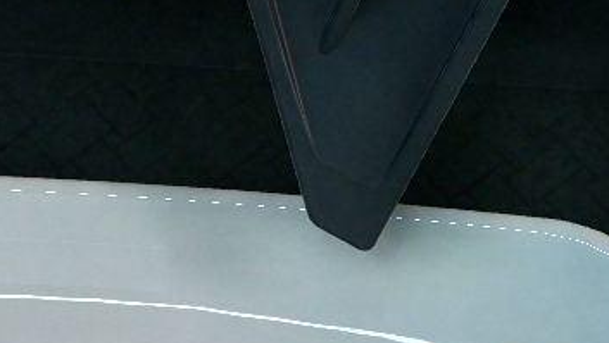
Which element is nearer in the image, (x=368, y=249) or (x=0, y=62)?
(x=368, y=249)

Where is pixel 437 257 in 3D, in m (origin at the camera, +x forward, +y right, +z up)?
(0.603, 0.024, -0.016)

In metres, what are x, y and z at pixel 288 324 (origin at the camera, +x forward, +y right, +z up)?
(0.609, -0.003, -0.028)

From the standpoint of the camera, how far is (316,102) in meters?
0.585

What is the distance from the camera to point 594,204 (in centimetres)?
62.9

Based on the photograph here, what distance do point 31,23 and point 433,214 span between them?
95 millimetres

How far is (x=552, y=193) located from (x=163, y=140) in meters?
0.075

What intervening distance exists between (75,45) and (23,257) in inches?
2.05

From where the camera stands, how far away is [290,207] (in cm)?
60.7

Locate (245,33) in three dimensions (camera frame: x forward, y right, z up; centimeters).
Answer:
(64.2, -1.1, 2.6)

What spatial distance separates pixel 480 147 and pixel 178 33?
6.2cm

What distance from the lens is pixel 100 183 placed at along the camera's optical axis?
611 mm

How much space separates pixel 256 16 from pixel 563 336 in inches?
3.16

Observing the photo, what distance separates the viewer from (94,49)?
646mm

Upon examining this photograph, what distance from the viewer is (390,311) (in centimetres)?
60.6

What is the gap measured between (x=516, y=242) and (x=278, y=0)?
0.062 m

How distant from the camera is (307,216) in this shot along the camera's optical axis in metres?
0.606

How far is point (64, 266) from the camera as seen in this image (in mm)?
613

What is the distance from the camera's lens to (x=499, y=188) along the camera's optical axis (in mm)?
631
